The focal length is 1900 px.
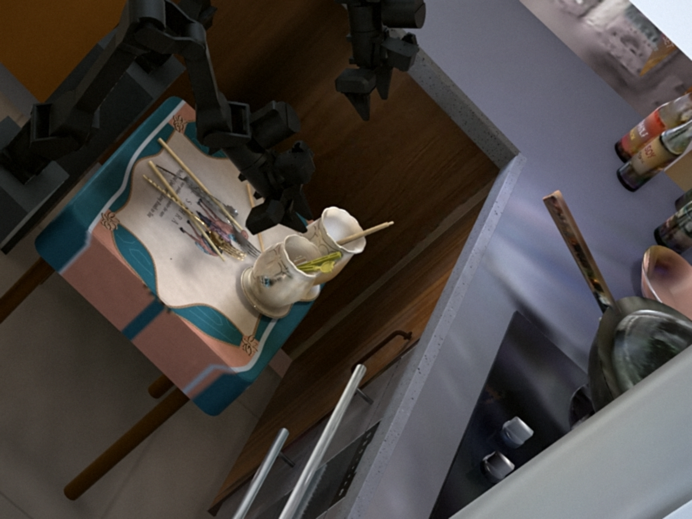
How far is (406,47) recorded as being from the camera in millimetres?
3246

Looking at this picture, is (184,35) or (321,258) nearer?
(184,35)

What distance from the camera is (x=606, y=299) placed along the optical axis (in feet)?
10.018

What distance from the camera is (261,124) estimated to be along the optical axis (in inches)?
119.15

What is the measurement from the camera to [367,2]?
126.24 inches

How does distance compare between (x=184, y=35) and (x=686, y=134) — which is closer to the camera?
(x=184, y=35)

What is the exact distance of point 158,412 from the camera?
3.268m

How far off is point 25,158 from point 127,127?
48.5cm

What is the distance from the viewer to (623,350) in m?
2.975

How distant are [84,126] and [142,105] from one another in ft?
1.450

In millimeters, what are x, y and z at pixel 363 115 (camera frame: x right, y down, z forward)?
(29, -248, 3276)

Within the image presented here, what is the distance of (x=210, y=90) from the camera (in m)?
2.949

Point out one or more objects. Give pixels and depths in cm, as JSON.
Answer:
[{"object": "gold fork", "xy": [218, 242], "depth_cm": 327.0}, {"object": "soy sauce bottle", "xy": [657, 161], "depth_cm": 359.9}, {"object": "silver fork", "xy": [241, 238], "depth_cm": 331.8}]

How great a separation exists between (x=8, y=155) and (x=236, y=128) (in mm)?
367

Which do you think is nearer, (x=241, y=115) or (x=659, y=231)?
(x=241, y=115)

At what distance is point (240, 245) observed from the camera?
330.5 cm

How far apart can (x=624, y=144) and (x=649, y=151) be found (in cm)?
9.8

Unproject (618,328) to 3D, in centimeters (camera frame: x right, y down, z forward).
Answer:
(43.3, 11.0, 302.1)
